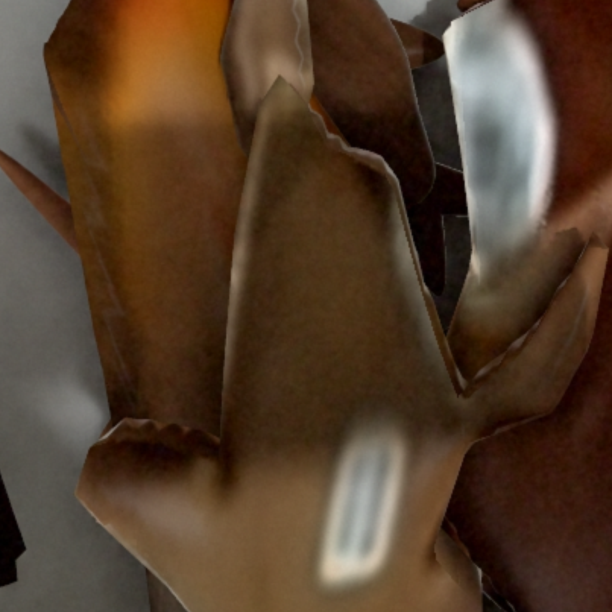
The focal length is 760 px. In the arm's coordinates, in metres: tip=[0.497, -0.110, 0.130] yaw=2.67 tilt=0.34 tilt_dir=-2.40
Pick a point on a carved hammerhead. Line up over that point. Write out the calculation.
Carved hammerhead: at (368, 438)
Spot straight below the gripper: (371, 361)
Error right in the image ~ -0.001 m
Error up in the image ~ -0.012 m
Image right, in the arm's axes = (cos(yaw), sin(yaw)) = (cos(2.67), sin(2.67)) = (-0.891, 0.454)
Image up, in the arm's axes = (-sin(yaw), cos(yaw)) = (-0.454, -0.891)
Move = error right * image right + error up * image up = -0.001 * (-0.891, 0.454) + (-0.012) * (-0.454, -0.891) = (0.006, 0.010) m
Goal = tip + move = (0.497, -0.110) + (0.006, 0.010) = (0.503, -0.100) m
Distance to move = sqrt(0.006**2 + 0.010**2) = 0.012 m
Lined up already (within 0.02 m)? 0.012 < 0.02, so yes
